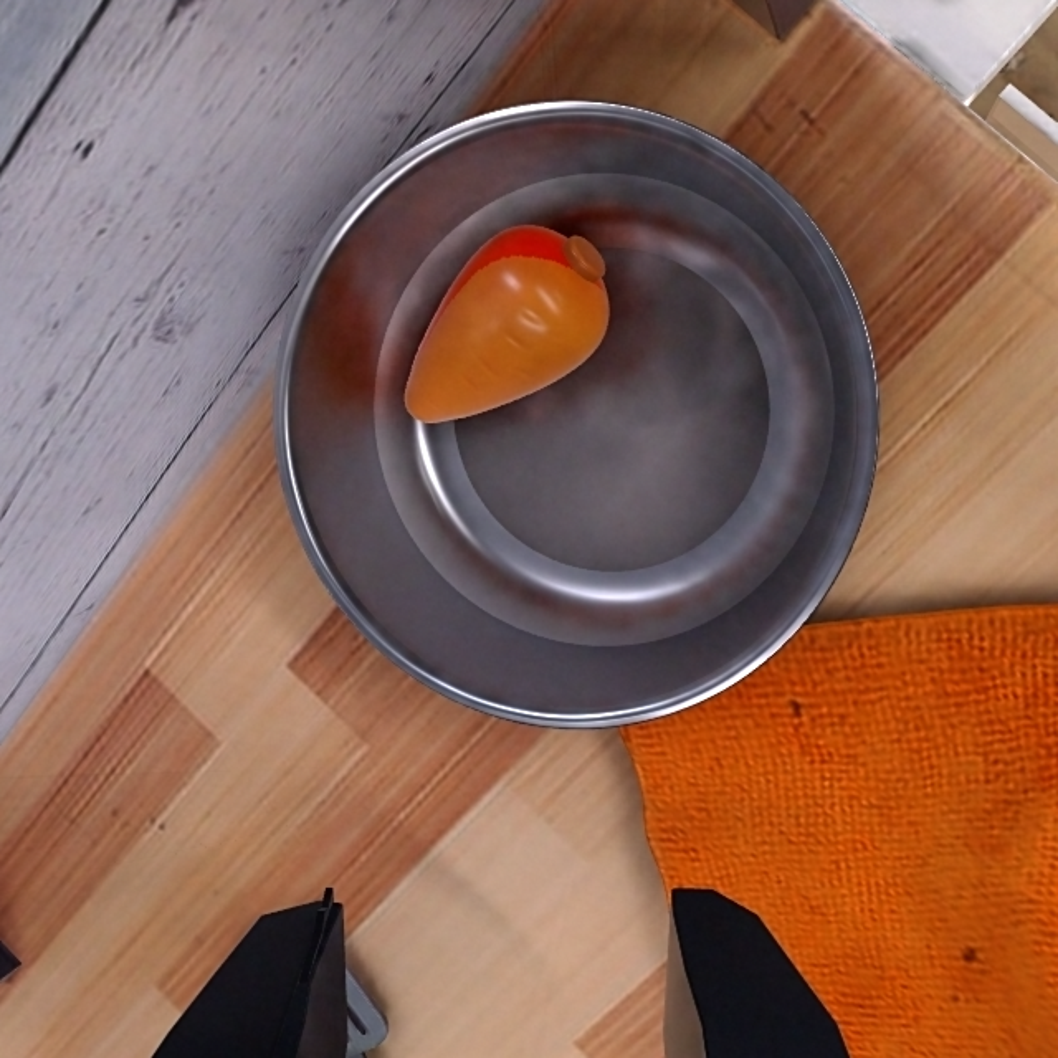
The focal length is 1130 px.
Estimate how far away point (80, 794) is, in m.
0.324
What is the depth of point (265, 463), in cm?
29.0
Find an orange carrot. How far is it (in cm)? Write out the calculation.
Location: (503, 308)
Edge pixels: (470, 416), (566, 237)
Size in pixels = sqrt((566 - 470)**2 + (416 - 237)**2) = 203 px
Physical size ~ 4.4 cm
Distance = focal length * physical size / size in pixels = 1130 * 4.4 / 203 = 24.5 cm
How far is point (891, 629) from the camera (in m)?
0.245
